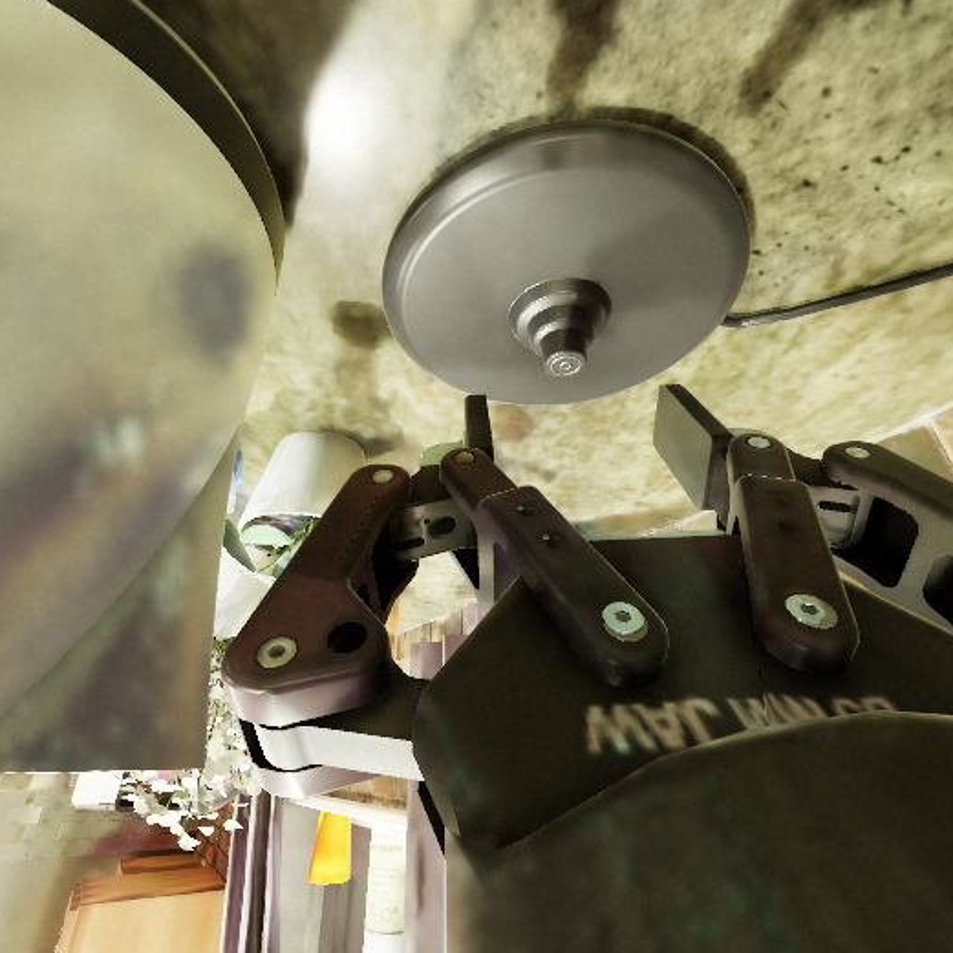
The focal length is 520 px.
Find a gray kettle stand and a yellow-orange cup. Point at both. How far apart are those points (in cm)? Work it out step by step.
Gray kettle stand: at (535, 310), depth ~ 22.5 cm
Yellow-orange cup: at (330, 835), depth ~ 105.8 cm
Gap in the image plane ~ 92.1 cm
Depth gap = 105.8 - 22.5 = 83.3 cm
Distance = sqrt(gap in the image plane**2 + depth gap**2) = sqrt(92.1**2 + 83.3**2) = 124.2 cm
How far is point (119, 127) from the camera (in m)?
0.12
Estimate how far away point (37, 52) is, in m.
0.11
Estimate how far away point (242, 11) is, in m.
0.15
